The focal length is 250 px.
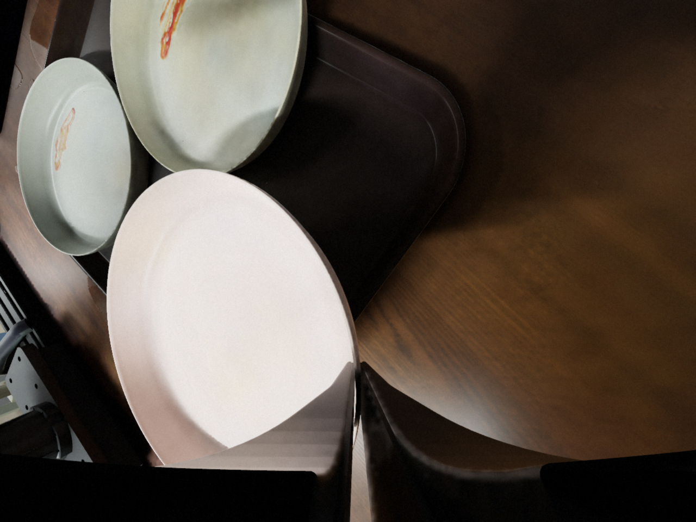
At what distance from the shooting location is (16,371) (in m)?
0.282

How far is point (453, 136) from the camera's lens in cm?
14.1

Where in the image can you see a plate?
(97, 155)

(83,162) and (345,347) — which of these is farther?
(83,162)

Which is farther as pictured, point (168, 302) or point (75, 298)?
point (75, 298)

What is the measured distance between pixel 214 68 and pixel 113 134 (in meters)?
0.142

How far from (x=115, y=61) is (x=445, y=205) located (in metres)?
0.291

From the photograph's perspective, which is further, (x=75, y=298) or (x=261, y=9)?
(x=75, y=298)

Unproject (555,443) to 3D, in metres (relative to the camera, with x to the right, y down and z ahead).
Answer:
(0.125, 0.110, 0.150)

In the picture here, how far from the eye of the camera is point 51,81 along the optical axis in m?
0.250

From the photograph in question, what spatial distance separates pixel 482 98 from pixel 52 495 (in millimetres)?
200

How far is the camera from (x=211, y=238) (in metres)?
0.148

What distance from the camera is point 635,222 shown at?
0.130 m

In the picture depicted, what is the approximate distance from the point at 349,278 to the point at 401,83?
0.128m

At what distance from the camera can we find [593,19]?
0.424ft

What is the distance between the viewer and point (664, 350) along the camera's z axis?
13.0 cm

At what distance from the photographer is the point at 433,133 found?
15.5 centimetres

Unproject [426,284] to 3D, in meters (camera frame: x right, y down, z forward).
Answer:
(0.052, 0.016, 0.167)
